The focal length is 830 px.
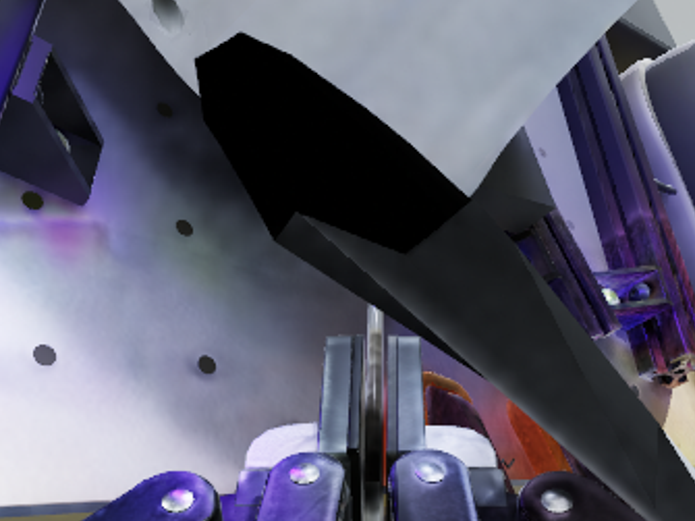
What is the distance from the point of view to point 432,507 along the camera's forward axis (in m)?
0.117

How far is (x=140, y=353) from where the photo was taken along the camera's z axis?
199mm

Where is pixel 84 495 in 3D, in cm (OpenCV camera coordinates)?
(-5.5, 4.9, 17.3)

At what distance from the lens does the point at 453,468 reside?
0.407ft

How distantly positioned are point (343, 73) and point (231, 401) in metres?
0.085

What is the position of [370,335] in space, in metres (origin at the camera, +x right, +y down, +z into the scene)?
(0.006, 0.018, 0.199)

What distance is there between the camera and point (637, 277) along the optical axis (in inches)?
13.83

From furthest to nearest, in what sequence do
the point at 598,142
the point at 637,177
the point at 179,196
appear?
the point at 598,142, the point at 637,177, the point at 179,196

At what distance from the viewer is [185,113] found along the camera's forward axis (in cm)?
25.1

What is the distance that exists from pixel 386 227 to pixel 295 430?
12.4 centimetres

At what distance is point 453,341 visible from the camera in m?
0.023

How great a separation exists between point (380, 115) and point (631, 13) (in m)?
0.362

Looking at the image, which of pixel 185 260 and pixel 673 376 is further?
pixel 673 376

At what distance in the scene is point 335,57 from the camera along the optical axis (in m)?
0.193

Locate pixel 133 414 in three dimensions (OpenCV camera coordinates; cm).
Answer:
(-4.8, 3.5, 19.0)

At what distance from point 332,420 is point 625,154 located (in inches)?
11.48

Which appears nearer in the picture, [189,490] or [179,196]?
[189,490]

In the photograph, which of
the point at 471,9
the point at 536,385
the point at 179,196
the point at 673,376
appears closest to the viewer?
the point at 536,385

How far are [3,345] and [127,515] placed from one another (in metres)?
0.077

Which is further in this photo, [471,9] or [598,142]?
[598,142]

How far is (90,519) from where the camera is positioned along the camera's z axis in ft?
0.381

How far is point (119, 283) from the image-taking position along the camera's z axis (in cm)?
20.5

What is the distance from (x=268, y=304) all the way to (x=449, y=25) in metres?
0.091
